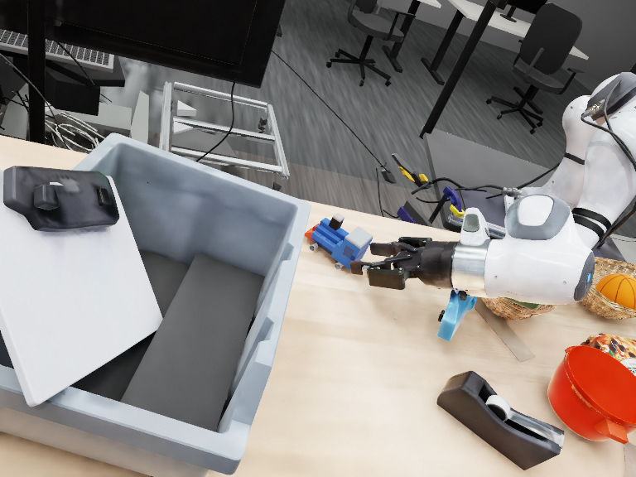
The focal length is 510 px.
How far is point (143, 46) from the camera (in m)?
1.58
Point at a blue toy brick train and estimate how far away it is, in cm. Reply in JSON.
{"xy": [334, 244], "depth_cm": 87.0}
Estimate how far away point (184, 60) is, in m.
1.64
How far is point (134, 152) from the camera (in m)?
0.66
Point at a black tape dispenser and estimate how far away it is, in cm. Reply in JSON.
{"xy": [500, 423], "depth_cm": 67.5}
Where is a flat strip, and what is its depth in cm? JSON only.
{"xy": [520, 350], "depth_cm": 87.5}
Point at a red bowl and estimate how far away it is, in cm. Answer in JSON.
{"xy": [578, 395], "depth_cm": 72.6}
